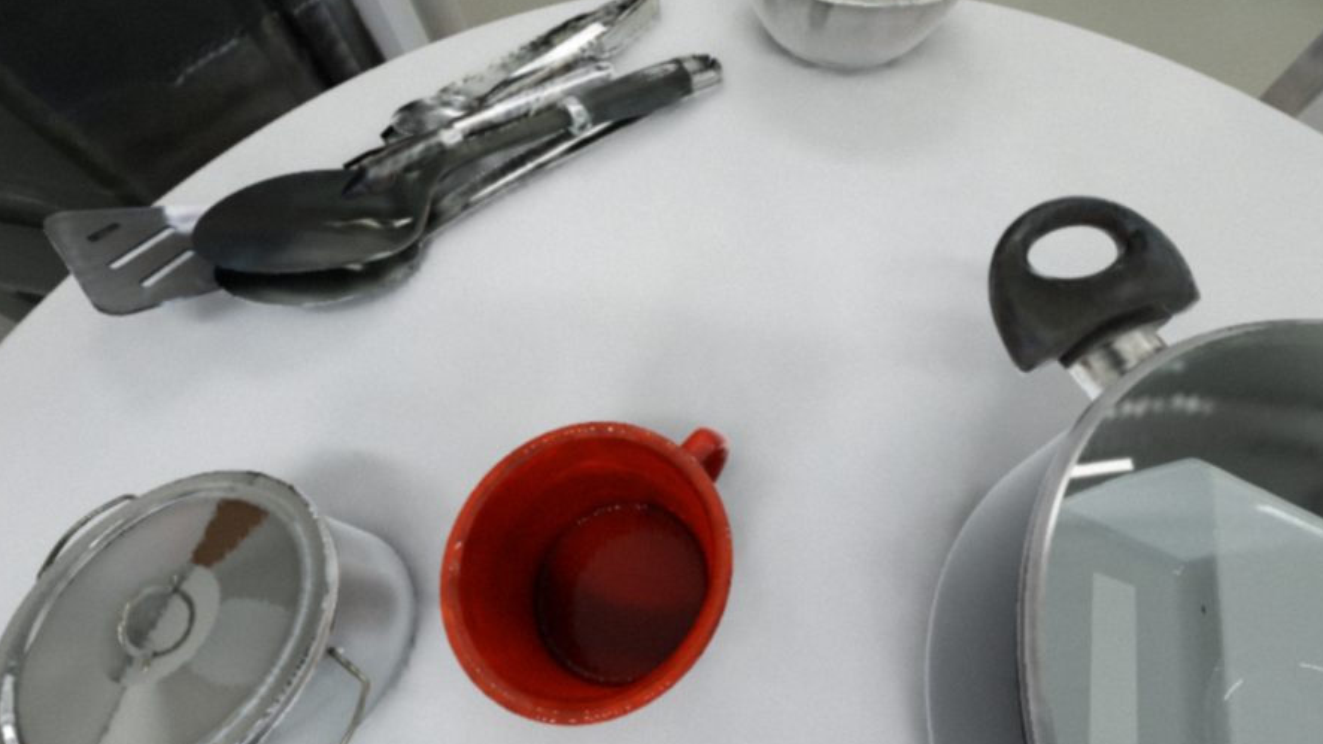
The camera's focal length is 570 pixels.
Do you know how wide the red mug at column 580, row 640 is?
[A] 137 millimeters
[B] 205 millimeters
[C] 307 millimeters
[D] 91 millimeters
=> D
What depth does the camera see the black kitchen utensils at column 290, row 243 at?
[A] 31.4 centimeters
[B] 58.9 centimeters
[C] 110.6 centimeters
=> A
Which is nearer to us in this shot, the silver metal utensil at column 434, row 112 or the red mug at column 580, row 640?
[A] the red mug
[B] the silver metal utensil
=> A
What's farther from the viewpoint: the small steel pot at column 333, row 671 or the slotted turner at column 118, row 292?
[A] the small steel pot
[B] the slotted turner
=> B
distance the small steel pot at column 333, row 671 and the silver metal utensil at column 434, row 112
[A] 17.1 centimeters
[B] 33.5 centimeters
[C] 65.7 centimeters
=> B
